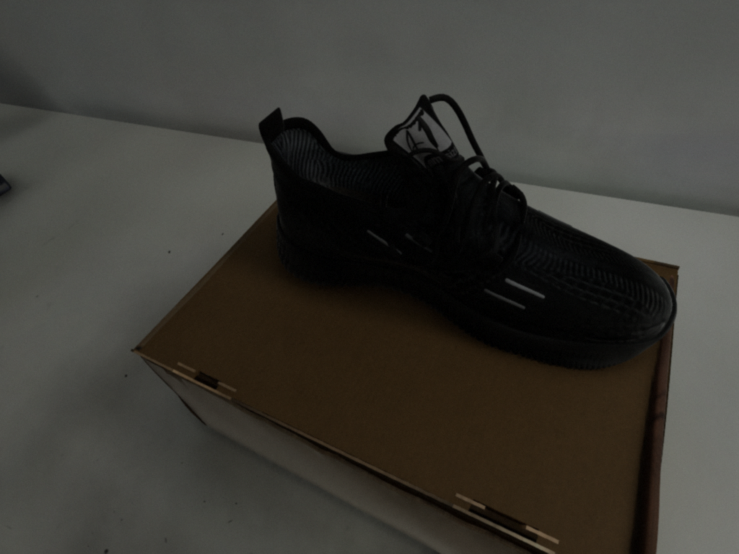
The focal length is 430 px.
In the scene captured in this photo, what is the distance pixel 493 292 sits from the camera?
24.7 cm

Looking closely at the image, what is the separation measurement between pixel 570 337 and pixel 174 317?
266 mm

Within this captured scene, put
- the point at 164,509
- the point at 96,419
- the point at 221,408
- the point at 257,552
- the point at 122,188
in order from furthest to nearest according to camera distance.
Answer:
the point at 122,188, the point at 96,419, the point at 164,509, the point at 257,552, the point at 221,408

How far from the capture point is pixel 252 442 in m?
0.329

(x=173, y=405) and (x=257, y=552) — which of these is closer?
(x=257, y=552)

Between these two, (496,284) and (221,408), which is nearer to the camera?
(496,284)

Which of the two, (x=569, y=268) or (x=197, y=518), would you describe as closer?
(x=569, y=268)

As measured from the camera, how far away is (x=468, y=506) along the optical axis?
21.5 centimetres

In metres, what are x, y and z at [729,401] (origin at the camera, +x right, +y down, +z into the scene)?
(0.299, 0.104, 0.355)

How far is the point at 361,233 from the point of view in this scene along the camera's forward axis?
0.860ft

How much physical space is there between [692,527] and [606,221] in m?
0.328

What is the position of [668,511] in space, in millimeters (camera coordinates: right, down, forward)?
(215, 169, 307)

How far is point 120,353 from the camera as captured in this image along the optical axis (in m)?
0.452

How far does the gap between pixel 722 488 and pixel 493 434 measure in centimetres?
21.6

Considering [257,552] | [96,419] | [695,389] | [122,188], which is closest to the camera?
[257,552]

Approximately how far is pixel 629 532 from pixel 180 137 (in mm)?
821

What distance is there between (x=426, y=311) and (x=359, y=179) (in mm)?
110

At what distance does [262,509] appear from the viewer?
13.19 inches

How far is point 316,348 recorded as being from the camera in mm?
285

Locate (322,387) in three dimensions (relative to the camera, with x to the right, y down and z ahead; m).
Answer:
(-0.029, 0.068, 0.266)

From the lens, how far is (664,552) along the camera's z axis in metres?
0.291

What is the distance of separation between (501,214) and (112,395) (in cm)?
40.1

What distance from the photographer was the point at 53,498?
0.357 m
